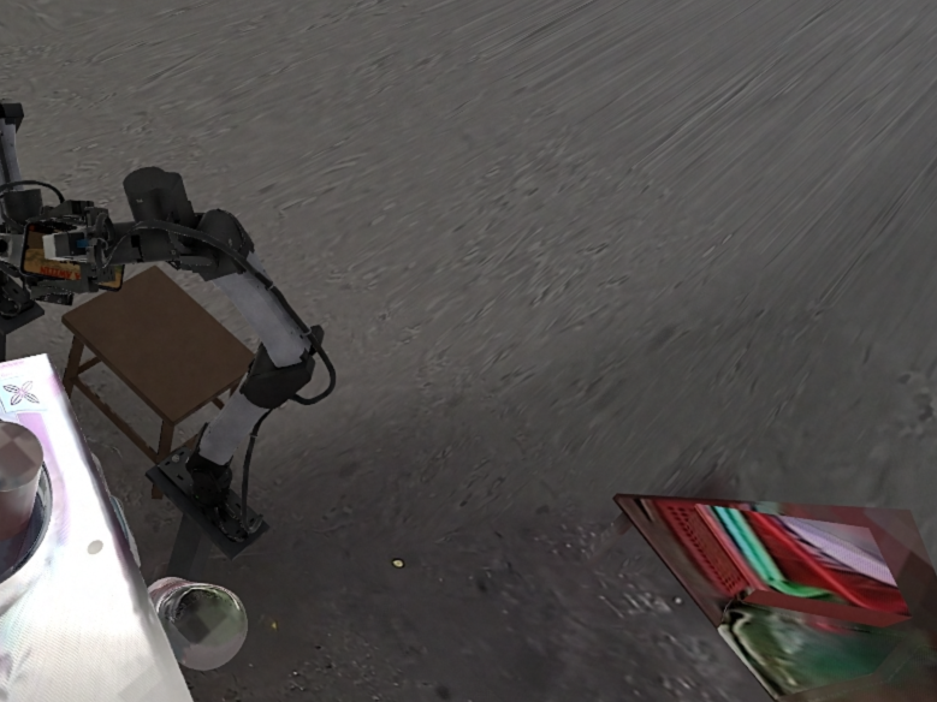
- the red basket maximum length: 0.43 m
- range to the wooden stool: 2.06 m
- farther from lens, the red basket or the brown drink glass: the red basket
